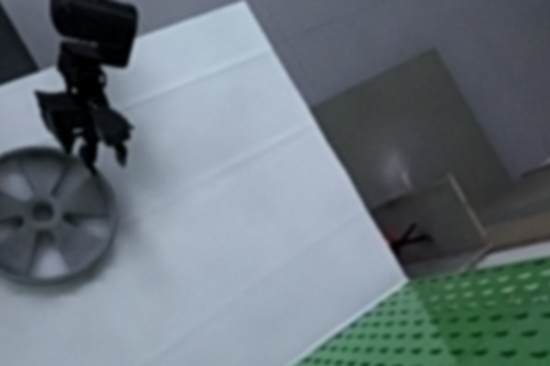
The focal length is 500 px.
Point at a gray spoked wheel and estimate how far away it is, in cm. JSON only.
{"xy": [90, 197], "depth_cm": 108.0}
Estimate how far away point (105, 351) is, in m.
1.047
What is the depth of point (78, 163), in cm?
108.6
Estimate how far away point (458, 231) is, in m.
1.807
